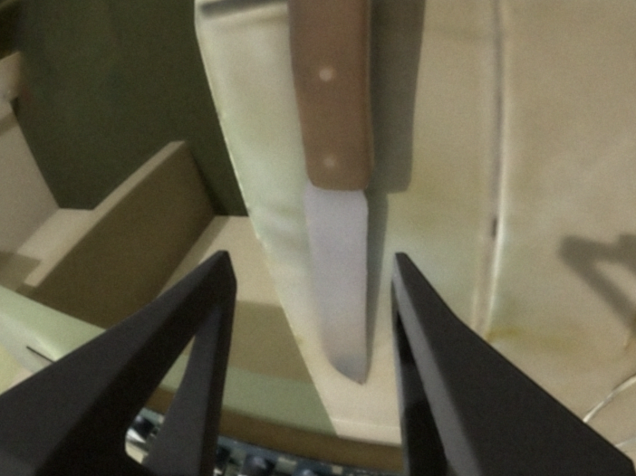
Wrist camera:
(1) I want to know how far the knife @ (340, 138) is from the camera. Use meters. Answer in JSON.
Solution: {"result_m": 0.165}
(2) In image terms, is the spot at pixel (257, 468) left of the end effector? Answer in JSON.
Solution: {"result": true}
(3) How much reach is still needed along the approach axis to get level with the spot at pixel (309, 475) (meters)? Answer in JSON.
Solution: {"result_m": 0.041}
(4) What distance along the pointing axis separates the jaws from the spot at pixel (257, 468) (meters)? Answer in JSON.
Solution: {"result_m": 0.048}
(5) Looking at the image, is the spot at pixel (309, 475) situated on the gripper's left or right? Answer in JSON.
Solution: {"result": "left"}
(6) How far left or right should I steer the arm to line up with the knife @ (340, 138) (meters)? Answer in JSON. Count right as positive.
Solution: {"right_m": 0.006}
